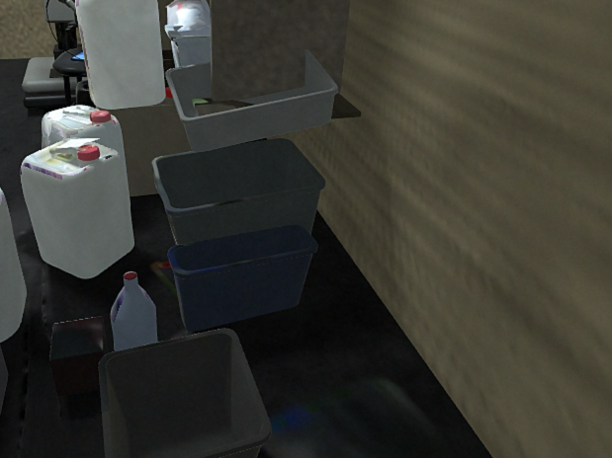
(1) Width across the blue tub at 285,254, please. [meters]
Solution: 0.26 meters
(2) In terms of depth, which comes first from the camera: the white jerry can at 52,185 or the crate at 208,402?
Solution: The crate
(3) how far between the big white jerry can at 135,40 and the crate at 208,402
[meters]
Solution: 1.24 meters
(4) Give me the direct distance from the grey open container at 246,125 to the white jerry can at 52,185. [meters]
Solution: 0.60 meters
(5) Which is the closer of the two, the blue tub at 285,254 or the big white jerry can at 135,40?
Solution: The blue tub
